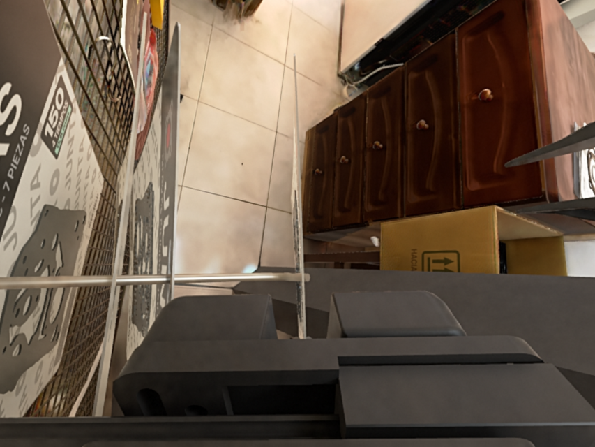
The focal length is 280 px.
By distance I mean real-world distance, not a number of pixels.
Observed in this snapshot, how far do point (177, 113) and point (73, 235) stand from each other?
238mm

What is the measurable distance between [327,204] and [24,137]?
95.0cm

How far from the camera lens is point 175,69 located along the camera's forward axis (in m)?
0.13

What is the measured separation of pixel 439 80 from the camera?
2.413 feet

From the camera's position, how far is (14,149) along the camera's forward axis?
12.5 centimetres

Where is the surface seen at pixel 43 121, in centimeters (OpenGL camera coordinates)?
(-13.9, 5.6, -15.0)

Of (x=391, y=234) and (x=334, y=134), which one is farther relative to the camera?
(x=334, y=134)

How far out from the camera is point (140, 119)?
46.6 centimetres

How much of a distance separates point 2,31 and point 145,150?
0.585 ft

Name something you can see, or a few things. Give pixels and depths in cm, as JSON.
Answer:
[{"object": "drawer", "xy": [383, 193], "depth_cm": 82.9}, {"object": "flat white panel", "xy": [296, 199], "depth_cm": 24.6}, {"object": "grey wire rack", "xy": [94, 12], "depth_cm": 26.6}]

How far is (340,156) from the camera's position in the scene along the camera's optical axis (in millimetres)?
1035

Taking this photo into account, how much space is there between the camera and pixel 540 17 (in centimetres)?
56.3

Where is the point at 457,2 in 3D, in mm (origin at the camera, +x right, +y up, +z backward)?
(572, 787, -1009)

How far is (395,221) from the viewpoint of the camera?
75.1 centimetres

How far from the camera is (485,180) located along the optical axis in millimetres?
600

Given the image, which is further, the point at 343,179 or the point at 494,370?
the point at 343,179

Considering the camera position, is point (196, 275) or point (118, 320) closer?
point (196, 275)

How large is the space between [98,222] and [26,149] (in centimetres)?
31.2
